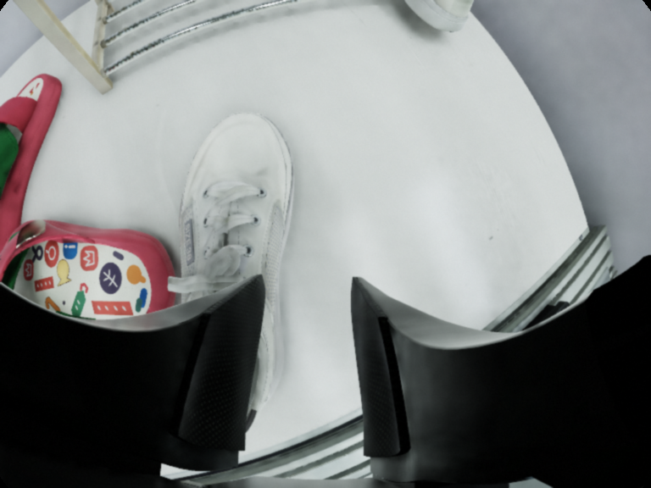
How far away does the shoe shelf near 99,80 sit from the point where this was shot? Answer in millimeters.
189
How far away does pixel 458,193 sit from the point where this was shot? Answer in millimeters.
253
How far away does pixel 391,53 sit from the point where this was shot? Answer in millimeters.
256
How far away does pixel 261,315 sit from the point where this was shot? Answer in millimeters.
113
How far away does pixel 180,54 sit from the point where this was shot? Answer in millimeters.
225
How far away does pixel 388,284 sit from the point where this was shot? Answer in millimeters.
238
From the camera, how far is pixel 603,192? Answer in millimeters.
283
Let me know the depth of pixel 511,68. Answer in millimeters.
284
